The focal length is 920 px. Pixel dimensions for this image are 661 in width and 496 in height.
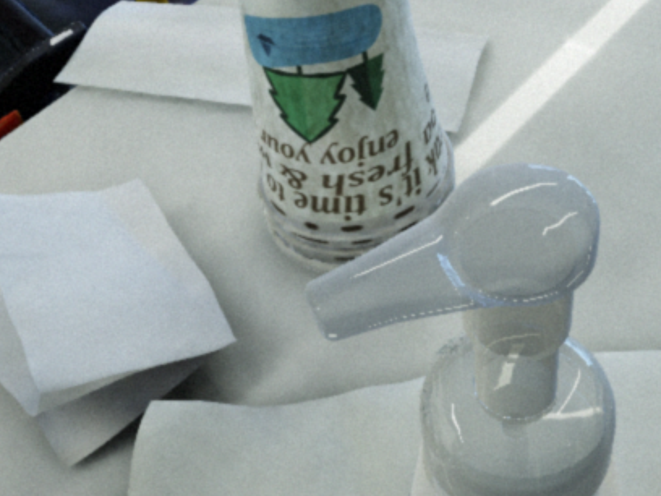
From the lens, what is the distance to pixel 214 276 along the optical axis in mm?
413

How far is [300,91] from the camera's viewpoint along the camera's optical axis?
0.340 m

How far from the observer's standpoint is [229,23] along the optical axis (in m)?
0.527

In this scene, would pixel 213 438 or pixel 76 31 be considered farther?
pixel 76 31

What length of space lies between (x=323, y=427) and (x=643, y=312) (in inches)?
5.36

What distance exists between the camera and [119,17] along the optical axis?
1.808 ft

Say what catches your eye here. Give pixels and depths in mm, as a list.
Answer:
- white folded paper napkin (89,281): 372 mm
- white paper sheet (146,60): 523 mm

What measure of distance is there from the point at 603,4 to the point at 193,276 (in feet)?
0.911

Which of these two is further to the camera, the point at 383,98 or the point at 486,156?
the point at 486,156

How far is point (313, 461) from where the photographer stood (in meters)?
0.331

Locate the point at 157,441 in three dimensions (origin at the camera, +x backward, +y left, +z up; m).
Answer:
(-0.329, 0.062, -0.069)

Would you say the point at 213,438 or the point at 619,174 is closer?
the point at 213,438

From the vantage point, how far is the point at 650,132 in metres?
0.433

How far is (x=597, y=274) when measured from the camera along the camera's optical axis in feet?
1.255

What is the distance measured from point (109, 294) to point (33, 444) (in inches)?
2.64

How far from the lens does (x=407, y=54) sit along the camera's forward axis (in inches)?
13.72

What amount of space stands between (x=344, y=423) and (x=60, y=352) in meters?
0.108

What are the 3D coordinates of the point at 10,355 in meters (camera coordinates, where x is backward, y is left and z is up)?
(-0.373, 0.130, -0.044)
